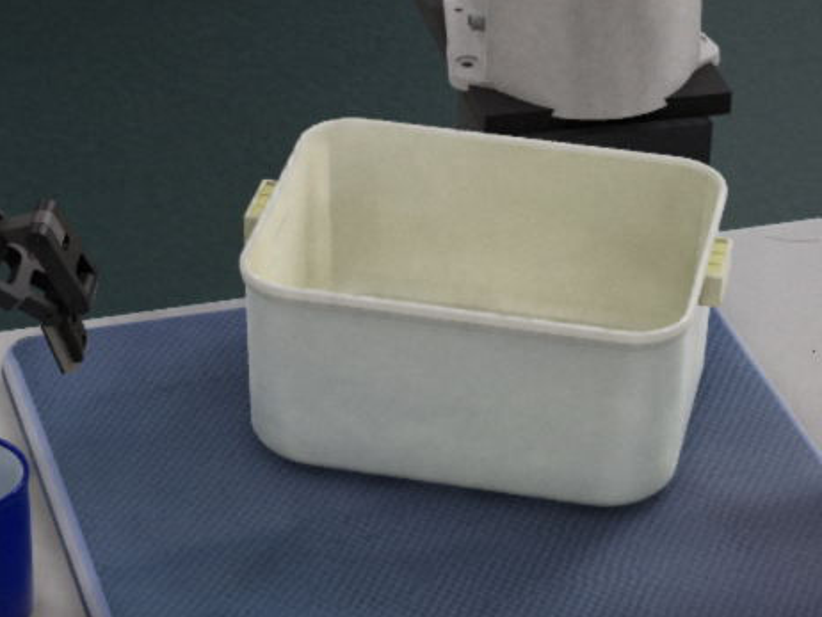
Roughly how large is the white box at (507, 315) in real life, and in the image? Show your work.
Physical size ≈ 25.6 cm
Endpoints: (243, 282), (706, 340)
Size in the image = √((706 − 243)² + (340 − 282)²) = 467 px
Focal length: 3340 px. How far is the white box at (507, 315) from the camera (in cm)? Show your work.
Distance from the camera = focal length × physical size / size in the image = 3340 × 25.6 / 467 = 183.1 cm
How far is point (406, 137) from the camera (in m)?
1.942
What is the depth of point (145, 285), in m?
3.510
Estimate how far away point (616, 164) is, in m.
1.917
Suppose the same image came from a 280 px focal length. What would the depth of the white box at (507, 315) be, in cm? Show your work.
Distance from the camera = focal length × physical size / size in the image = 280 × 25.6 / 467 = 15.3 cm
